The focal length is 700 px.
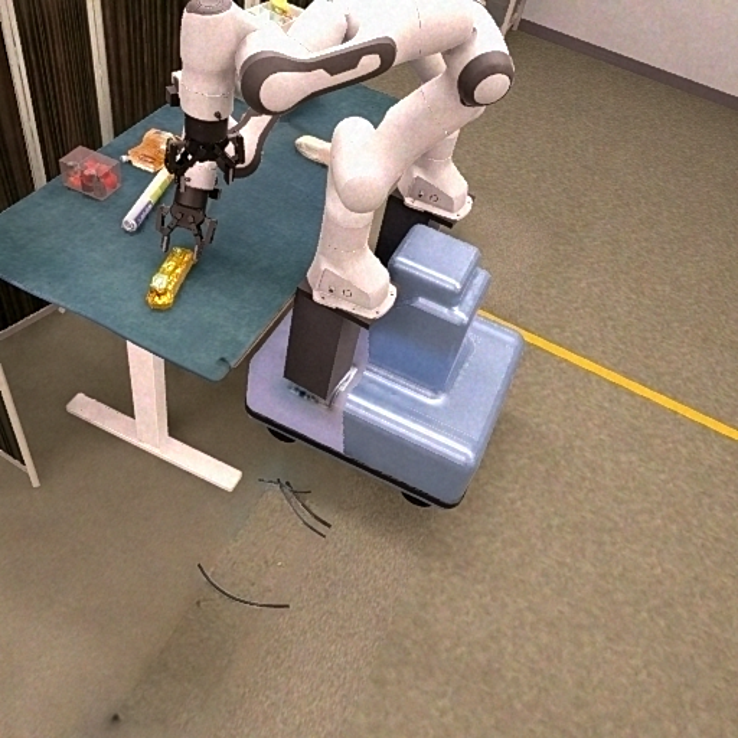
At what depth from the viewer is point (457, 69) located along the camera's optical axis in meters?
1.24

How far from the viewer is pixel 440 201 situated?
6.448 feet

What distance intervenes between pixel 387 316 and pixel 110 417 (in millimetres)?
960

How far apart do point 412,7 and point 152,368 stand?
3.739 ft

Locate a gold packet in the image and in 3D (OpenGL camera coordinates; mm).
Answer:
(173,270), at (-448, 226, -1597)

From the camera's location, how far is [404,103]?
137.7 cm

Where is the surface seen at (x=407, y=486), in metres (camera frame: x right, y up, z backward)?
(0.112, -0.345, -2.049)

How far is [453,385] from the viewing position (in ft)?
6.75

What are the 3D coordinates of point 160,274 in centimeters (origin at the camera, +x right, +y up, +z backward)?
(-47.2, 21.4, -158.0)

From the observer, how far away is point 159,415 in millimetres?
2036

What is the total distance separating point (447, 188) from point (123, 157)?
0.89 metres

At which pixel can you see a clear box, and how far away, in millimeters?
(94, 178), 1728 millimeters

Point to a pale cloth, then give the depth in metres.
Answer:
[314, 152], 2.053 metres

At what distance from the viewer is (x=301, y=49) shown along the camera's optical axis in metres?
1.47

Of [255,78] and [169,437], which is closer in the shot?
[255,78]

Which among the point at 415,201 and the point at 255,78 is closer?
the point at 255,78

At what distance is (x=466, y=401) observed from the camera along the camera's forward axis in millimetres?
2033

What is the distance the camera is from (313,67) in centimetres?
108.4

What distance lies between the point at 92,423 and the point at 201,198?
0.96 m

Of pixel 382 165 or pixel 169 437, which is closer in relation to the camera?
pixel 382 165
